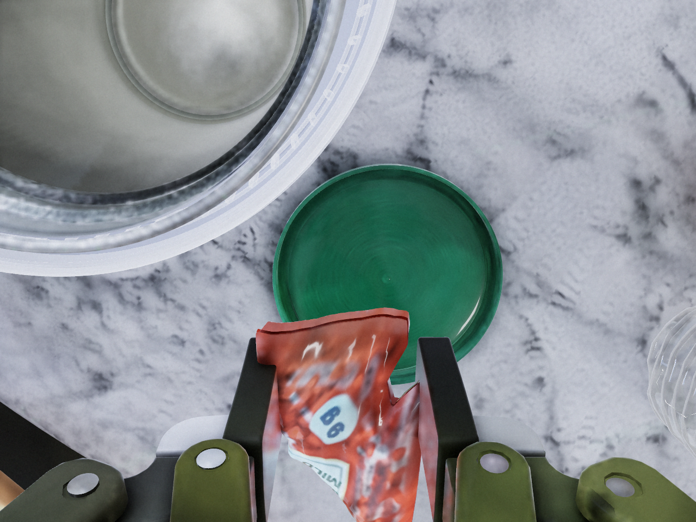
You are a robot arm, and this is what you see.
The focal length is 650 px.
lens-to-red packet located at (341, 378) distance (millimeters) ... 140
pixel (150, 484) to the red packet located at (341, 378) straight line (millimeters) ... 47
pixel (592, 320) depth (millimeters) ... 258
